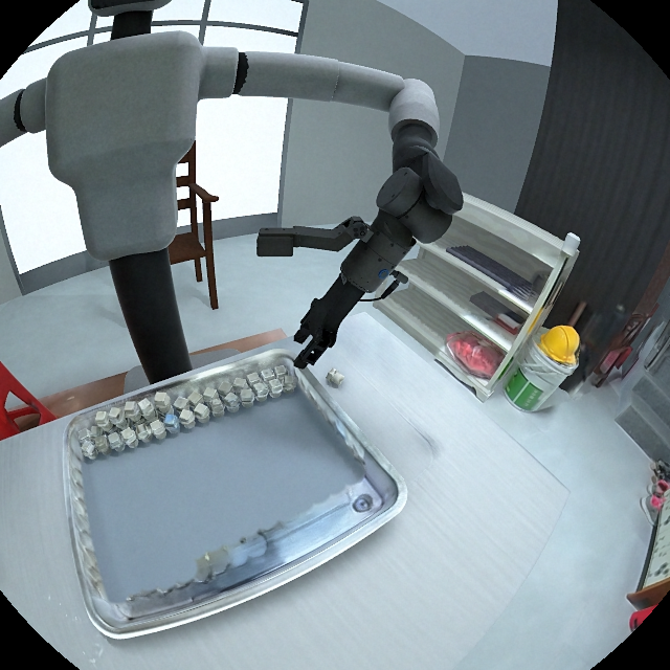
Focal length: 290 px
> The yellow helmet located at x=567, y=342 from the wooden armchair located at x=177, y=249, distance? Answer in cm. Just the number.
213.2
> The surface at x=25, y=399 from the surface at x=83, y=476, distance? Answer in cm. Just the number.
91.2
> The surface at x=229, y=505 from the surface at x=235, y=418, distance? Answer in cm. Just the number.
14.8
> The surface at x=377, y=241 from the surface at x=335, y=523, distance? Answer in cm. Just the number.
35.4
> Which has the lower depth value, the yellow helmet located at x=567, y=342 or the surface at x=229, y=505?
surface at x=229, y=505
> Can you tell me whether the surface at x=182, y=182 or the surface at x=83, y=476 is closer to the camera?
surface at x=83, y=476
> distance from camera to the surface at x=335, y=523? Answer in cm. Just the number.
31.9
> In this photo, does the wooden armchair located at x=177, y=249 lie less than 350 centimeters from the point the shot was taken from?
Yes
